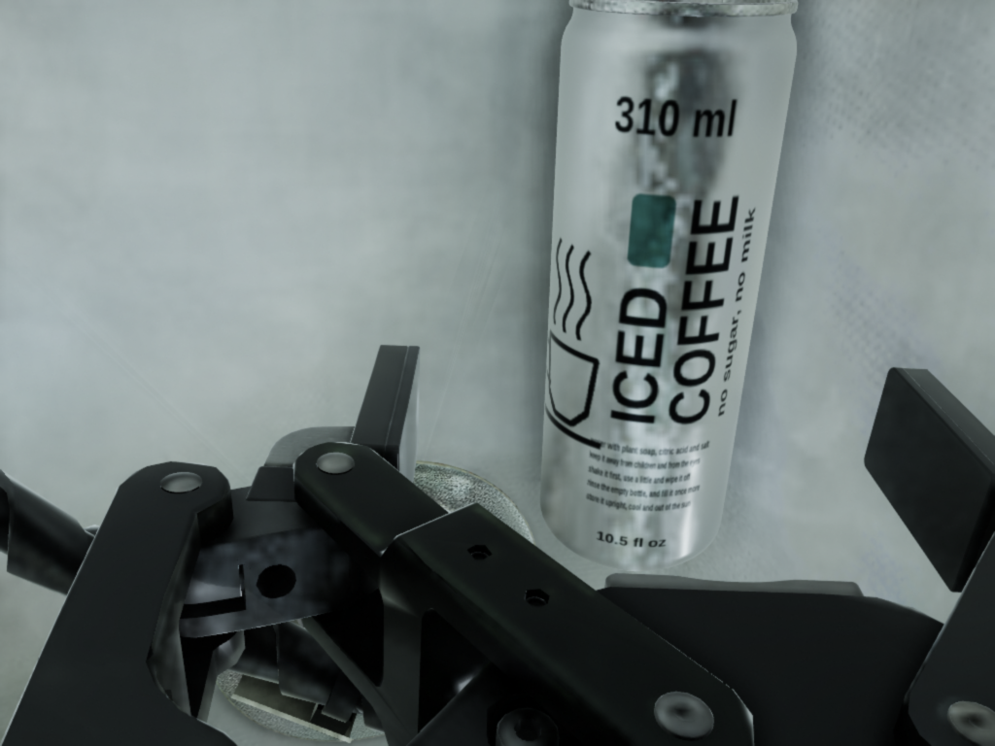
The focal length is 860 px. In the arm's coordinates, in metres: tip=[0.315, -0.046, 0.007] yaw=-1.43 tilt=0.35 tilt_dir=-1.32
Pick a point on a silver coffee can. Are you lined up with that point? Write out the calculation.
Silver coffee can: pixel (707, 178)
Where the gripper would land: (476, 245)
Offset right in the image ≈ 0.035 m
Offset up in the image ≈ 0.031 m
Image right, in the arm's axes = (cos(yaw), sin(yaw)) = (cos(-1.43), sin(-1.43)) = (0.140, -0.990)
Image up, in the arm's axes = (-sin(yaw), cos(yaw)) = (0.990, 0.140)
Move = offset right · image right + offset up · image up = 0.035 · (0.140, -0.990) + 0.031 · (0.990, 0.140) = (0.036, -0.030) m
Goal = tip + move = (0.315, -0.046) + (0.036, -0.030) = (0.351, -0.076) m
Distance to move = √(0.036² + (-0.030)²) = 0.047 m
Lined up (within 0.02 m)? 0.047 ≥ 0.02, so no
